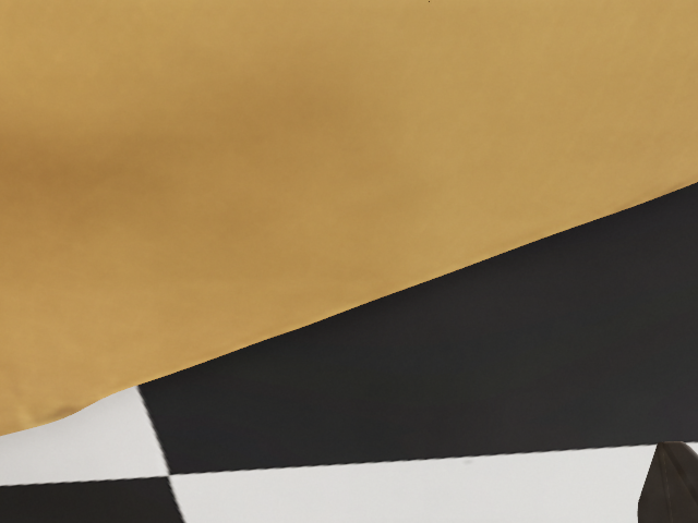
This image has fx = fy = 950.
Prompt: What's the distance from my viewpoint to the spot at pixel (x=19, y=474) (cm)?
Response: Estimated at 22.2 centimeters.

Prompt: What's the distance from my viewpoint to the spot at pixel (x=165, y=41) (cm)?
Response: Estimated at 14.4 centimeters.

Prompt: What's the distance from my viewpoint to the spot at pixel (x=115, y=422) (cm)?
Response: Estimated at 20.9 centimeters.

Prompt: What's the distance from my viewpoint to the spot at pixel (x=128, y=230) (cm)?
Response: Estimated at 16.7 centimeters.

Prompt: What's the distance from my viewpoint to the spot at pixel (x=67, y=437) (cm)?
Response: Estimated at 21.3 centimeters.

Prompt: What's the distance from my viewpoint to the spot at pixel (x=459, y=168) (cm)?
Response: Estimated at 15.8 centimeters.

